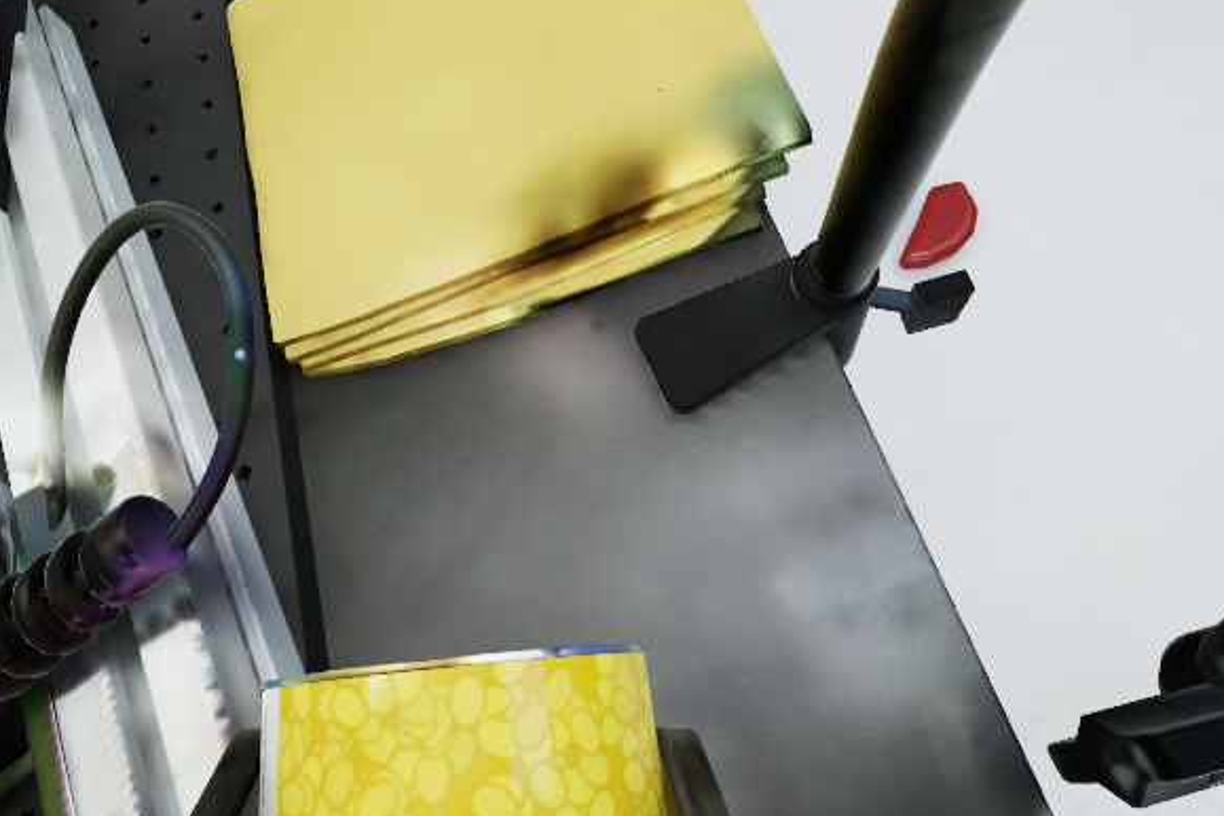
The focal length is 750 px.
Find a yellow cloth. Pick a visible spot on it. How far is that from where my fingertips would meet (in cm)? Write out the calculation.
Where the fingertips would meet: pixel (470, 748), depth ≈ 13.1 cm
Yellow cloth: pixel (402, 130), depth ≈ 24.8 cm
Ahead = object depth - fingertip depth = 24.8 - 13.1 = 11.7 cm
Right of the fingertips ≈ -2.8 cm
Down from the fingertips ≈ -14.7 cm
Total distance = √(ahead² + right² + down²) = √(11.7² + (-2.8)² + (-14.7)²) = 19.0 cm
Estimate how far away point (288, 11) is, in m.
0.29
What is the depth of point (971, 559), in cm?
80.7
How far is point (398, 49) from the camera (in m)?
0.26
